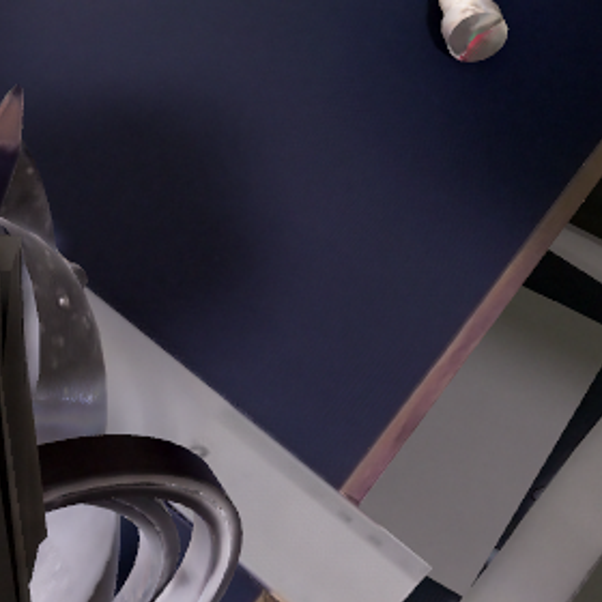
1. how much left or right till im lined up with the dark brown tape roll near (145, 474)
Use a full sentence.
The lateral offset of the dark brown tape roll near (145, 474) from the gripper fingertips is 3.9 cm left.
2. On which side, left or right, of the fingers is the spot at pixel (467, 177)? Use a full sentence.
Compared with the jaws, the spot at pixel (467, 177) is off to the right.
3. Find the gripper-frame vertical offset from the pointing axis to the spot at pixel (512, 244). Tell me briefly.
You'd move 7.5 cm down.
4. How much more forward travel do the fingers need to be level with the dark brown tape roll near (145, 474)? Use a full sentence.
The dark brown tape roll near (145, 474) lies ahead of the gripper tips, along the gripper axis, by 9.9 cm.
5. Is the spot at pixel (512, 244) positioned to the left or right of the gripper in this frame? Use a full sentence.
In this image, the spot at pixel (512, 244) sits on the gripper's right.
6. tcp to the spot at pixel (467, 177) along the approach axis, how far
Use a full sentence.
Moving straight along its axis, the tool tip reaches the level of the spot at pixel (467, 177) after 29.5 cm.
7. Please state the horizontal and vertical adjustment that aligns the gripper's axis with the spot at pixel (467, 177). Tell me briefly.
Shift 3.0 cm right and 5.9 cm down.
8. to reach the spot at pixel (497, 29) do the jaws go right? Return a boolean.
True
